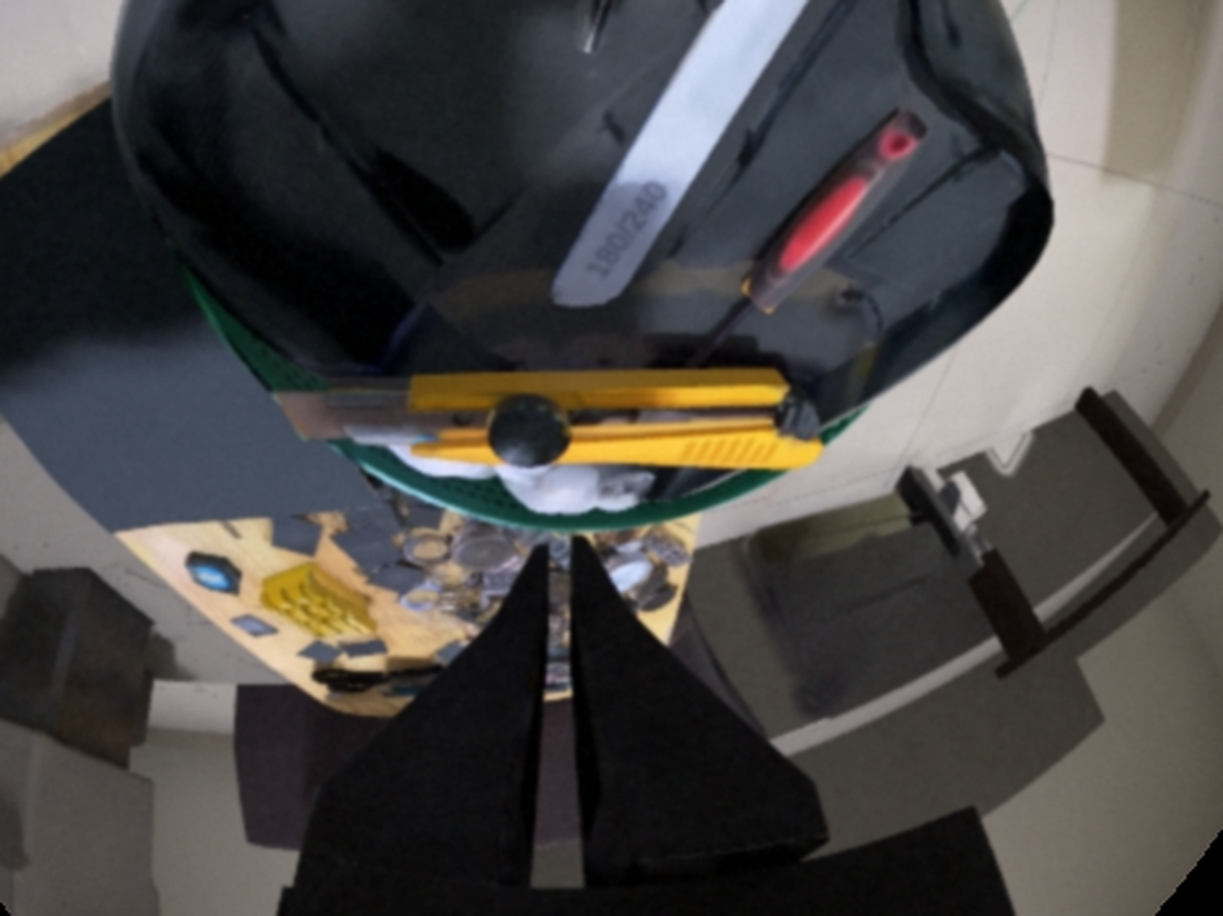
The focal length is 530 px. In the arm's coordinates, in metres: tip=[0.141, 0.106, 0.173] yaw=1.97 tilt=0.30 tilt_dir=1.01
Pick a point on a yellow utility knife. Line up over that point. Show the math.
Yellow utility knife: at (693, 428)
Going straight down, the gripper lands at: (518, 331)
Offset right in the picture ≈ 0.054 m
Offset up in the picture ≈ -0.022 m
Picture right, in the arm's axes = (cos(yaw), sin(yaw)) = (cos(1.97), sin(1.97)) = (-0.389, 0.921)
Picture up, in the arm's axes = (-sin(yaw), cos(yaw)) = (-0.921, -0.389)
Move = offset right × picture right + offset up × picture up = 0.054 × (-0.389, 0.921) + (-0.022) × (-0.921, -0.389) = (-0.001, 0.058) m
Goal = tip + move = (0.141, 0.106) + (-0.001, 0.058) = (0.140, 0.164) m
Distance to move = √((-0.001)² + 0.058²) = 0.058 m
Lined up already (within 0.02 m)? 0.058 ≥ 0.02, so no
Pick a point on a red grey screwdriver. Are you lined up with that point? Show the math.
Red grey screwdriver: at (810, 251)
Going straight down, the gripper lands at: (518, 331)
Offset right in the picture ≈ 0.088 m
Offset up in the picture ≈ 0.039 m
Picture right, in the arm's axes = (cos(yaw), sin(yaw)) = (cos(1.97), sin(1.97)) = (-0.389, 0.921)
Picture up, in the arm's axes = (-sin(yaw), cos(yaw)) = (-0.921, -0.389)
Move = offset right × picture right + offset up × picture up = 0.088 × (-0.389, 0.921) + 0.039 × (-0.921, -0.389) = (-0.070, 0.066) m
Goal = tip + move = (0.141, 0.106) + (-0.070, 0.066) = (0.071, 0.172) m
Distance to move = √((-0.070)² + 0.066²) = 0.096 m
Lined up (within 0.02 m)? 0.096 ≥ 0.02, so no
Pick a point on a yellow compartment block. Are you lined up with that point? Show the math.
Yellow compartment block: at (334, 605)
Going straight down, the gripper lands at: (518, 331)
Offset right in the picture ≈ -0.136 m
Offset up in the picture ≈ -0.220 m
Picture right, in the arm's axes = (cos(yaw), sin(yaw)) = (cos(1.97), sin(1.97)) = (-0.389, 0.921)
Picture up, in the arm's axes = (-sin(yaw), cos(yaw)) = (-0.921, -0.389)
Move = offset right × picture right + offset up × picture up = -0.136 × (-0.389, 0.921) + (-0.220) × (-0.921, -0.389) = (0.256, -0.040) m
Goal = tip + move = (0.141, 0.106) + (0.256, -0.040) = (0.397, 0.066) m
Distance to move = √(0.256² + (-0.040)²) = 0.259 m
Lined up (within 0.02 m)? 0.259 ≥ 0.02, so no
